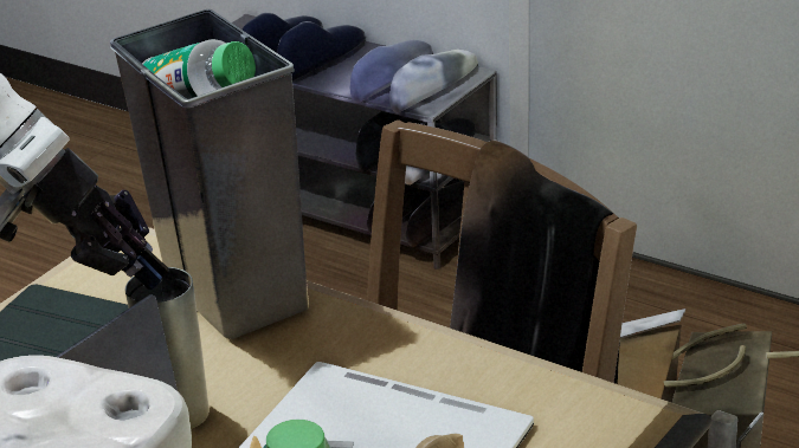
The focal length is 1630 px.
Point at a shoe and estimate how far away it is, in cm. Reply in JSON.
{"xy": [322, 46], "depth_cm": 362.5}
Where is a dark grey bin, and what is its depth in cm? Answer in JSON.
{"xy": [225, 264], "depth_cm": 205.8}
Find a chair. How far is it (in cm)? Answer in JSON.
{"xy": [443, 160], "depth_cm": 234.7}
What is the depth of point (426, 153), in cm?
235.8
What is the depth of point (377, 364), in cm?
206.5
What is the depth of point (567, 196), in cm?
216.9
